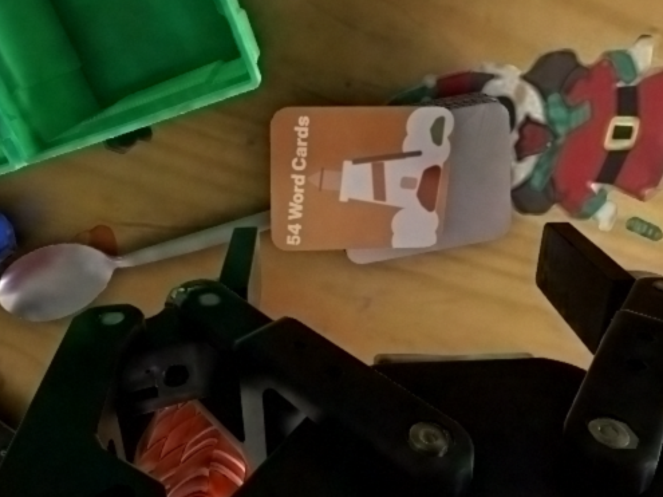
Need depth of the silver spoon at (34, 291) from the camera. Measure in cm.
24.2 centimeters
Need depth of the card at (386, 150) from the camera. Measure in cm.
20.0 centimeters
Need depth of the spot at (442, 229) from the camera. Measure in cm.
21.7 centimeters
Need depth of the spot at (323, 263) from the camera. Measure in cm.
25.3 centimeters
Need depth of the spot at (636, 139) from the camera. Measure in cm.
23.3 centimeters
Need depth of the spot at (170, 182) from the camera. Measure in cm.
23.2 centimeters
